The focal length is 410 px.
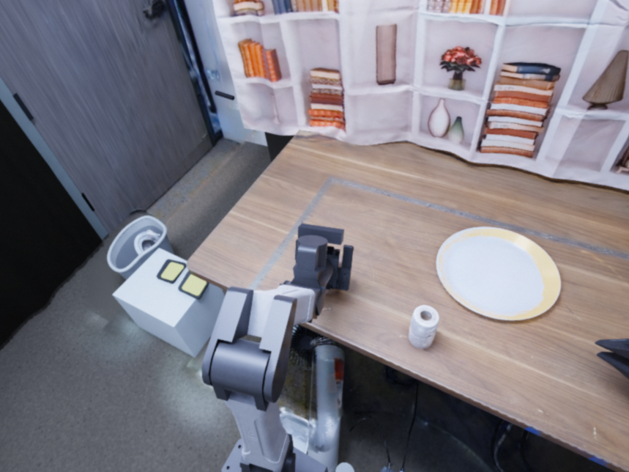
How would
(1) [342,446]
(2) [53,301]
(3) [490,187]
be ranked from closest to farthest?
(3) [490,187], (1) [342,446], (2) [53,301]

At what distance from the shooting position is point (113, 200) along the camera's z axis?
2.328m

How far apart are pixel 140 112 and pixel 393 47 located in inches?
68.65

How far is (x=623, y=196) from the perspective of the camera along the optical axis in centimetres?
112.2

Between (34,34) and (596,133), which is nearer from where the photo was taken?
(596,133)

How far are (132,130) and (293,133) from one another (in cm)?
133.2

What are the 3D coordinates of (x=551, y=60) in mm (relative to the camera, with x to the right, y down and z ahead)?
(536, -401, 967)

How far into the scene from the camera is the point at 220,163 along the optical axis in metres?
2.713

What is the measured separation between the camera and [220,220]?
2376 mm

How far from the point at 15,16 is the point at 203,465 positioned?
1.964 meters

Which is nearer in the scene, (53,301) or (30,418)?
(30,418)

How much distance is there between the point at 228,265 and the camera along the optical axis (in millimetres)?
1068

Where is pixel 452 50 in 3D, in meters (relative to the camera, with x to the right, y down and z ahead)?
(0.344, -0.466, 1.047)

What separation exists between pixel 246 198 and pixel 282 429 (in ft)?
2.425

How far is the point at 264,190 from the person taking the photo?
1.242 m

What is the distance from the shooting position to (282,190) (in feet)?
4.061

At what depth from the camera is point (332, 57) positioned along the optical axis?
119.3cm
